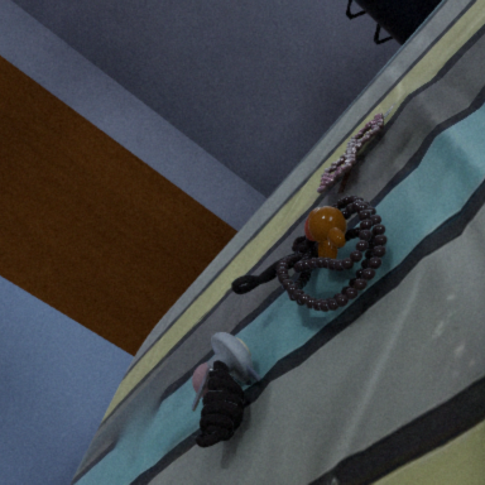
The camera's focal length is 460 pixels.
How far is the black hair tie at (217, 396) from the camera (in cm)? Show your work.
True span ~ 3.9 cm
Edges: (197, 444), (242, 341)
Span in the image = sqrt((242 - 197)**2 + (444 - 341)**2) = 112 px
Distance from the camera = focal length * true span / span in the image = 460 * 3.9 / 112 = 16.0 cm
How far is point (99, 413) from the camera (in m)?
0.743
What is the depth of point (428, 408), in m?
0.094
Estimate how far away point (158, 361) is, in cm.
32.6
